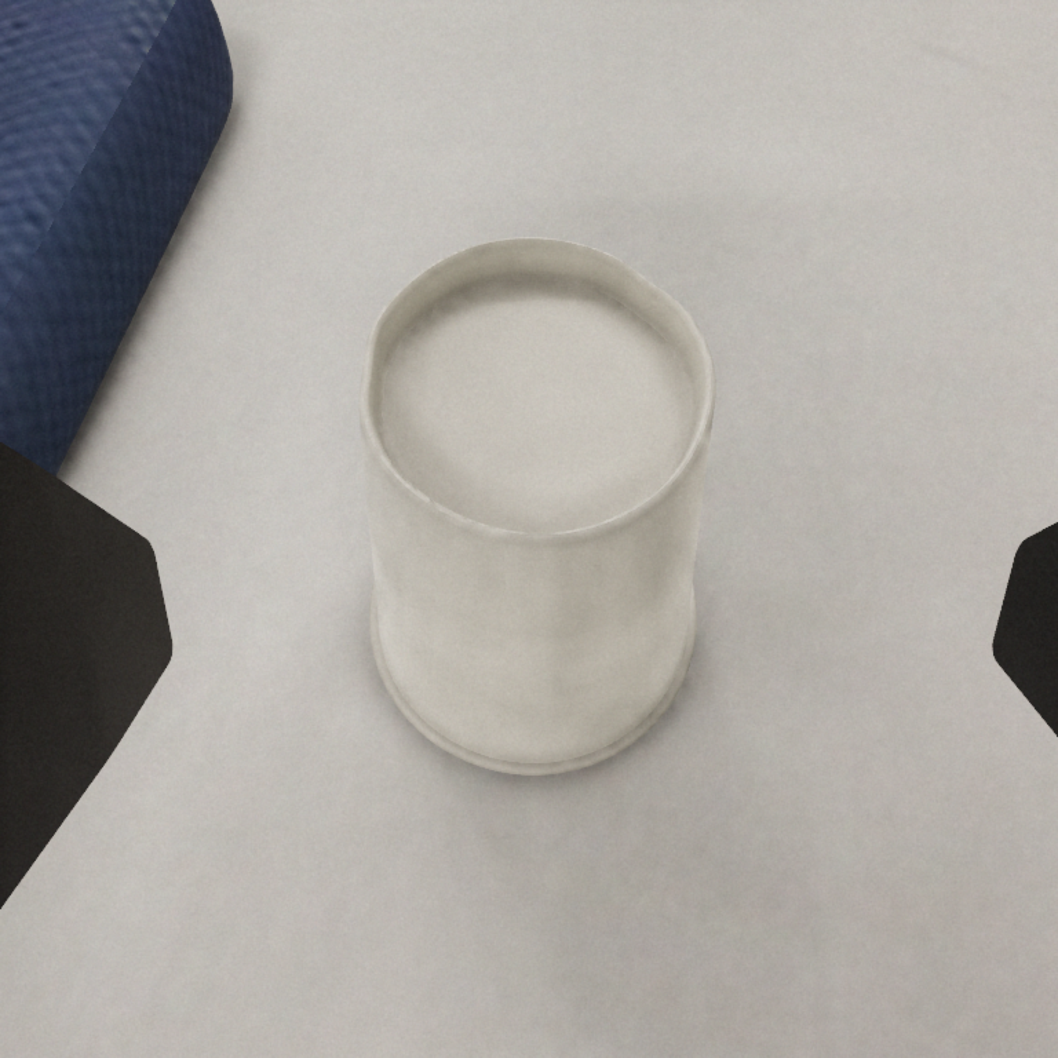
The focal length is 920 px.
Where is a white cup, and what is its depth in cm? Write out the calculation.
Position in the image: (502, 621)
Edge pixels: (365, 492), (699, 519)
Size in the image = sqrt((699 - 365)^2 + (519 - 492)^2) = 335 px
Physical size ≈ 5.2 cm
Depth = focal length * physical size / size in the image = 920 * 5.2 / 335 = 14.3 cm
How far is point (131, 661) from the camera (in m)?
0.074
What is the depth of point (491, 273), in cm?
14.8
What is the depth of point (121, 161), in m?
0.235
